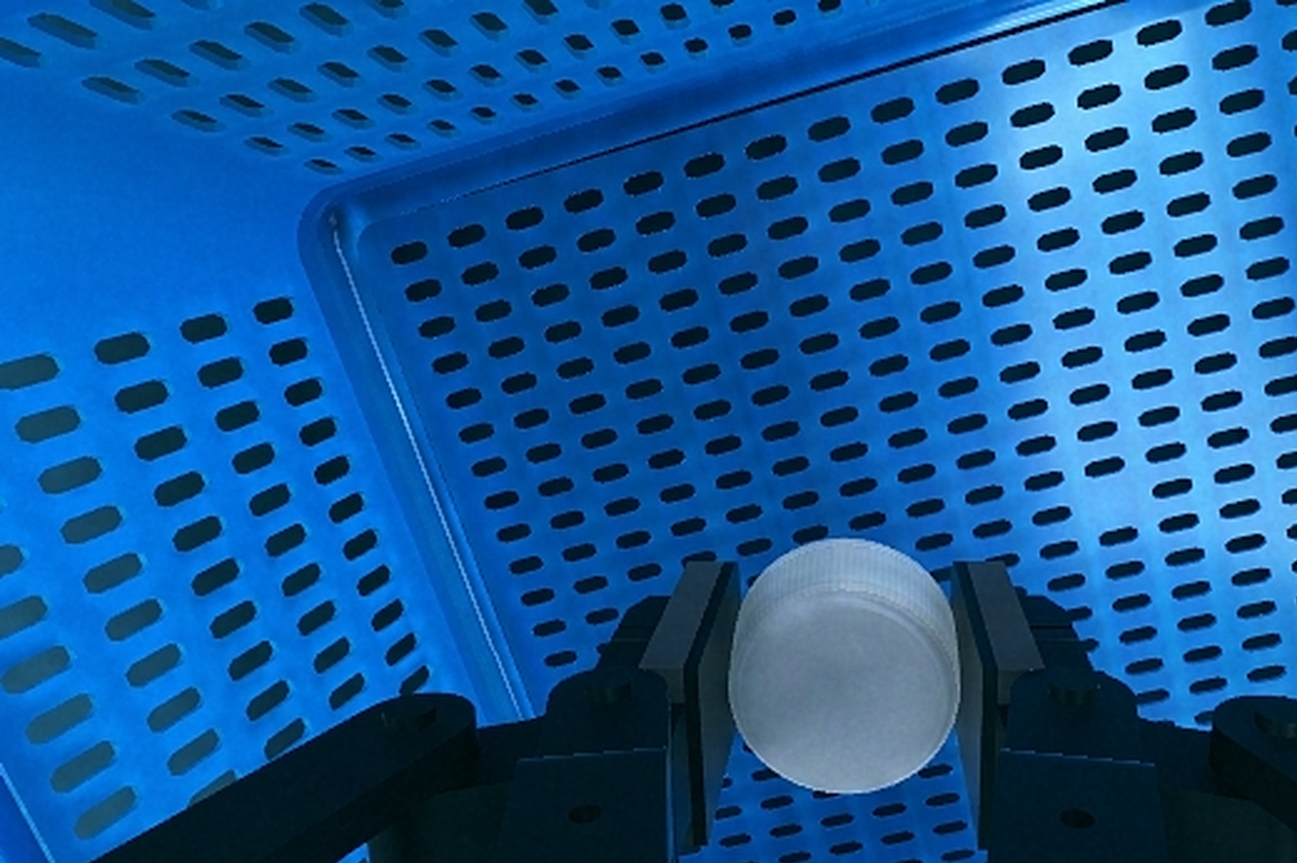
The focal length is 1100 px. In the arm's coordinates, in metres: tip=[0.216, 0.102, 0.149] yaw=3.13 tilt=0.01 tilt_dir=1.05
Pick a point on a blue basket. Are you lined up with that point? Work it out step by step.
Blue basket: at (83, 185)
Spot straight below the gripper: (853, 476)
Offset right in the picture ≈ -0.111 m
Offset up in the picture ≈ 0.062 m
Picture right, in the arm's axes = (cos(yaw), sin(yaw)) = (cos(3.13), sin(3.13)) = (-1.000, 0.012)
Picture up, in the arm's axes = (-sin(yaw), cos(yaw)) = (-0.012, -1.000)
Move = offset right · picture right + offset up · picture up = -0.111 · (-1.000, 0.012) + 0.062 · (-0.012, -1.000) = (0.110, -0.063) m
Target = tip + move = (0.216, 0.102) + (0.110, -0.063) = (0.326, 0.039) m
Distance to move = √(0.110² + (-0.063)²) = 0.127 m
Lined up (within 0.02 m)? 0.127 ≥ 0.02, so no
